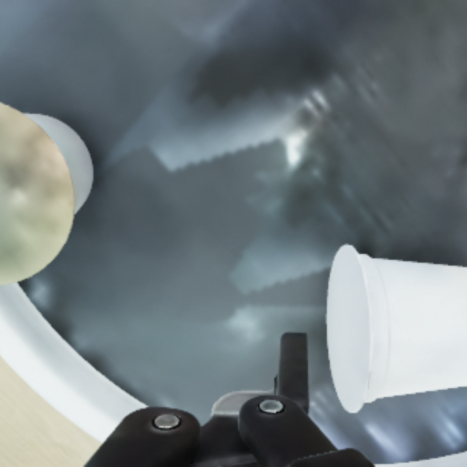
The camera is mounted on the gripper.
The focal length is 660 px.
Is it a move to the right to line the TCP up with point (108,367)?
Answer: no
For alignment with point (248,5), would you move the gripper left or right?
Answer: left
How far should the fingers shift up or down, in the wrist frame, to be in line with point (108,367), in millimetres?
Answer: 29 millimeters down
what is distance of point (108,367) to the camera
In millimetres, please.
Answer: 234 millimeters
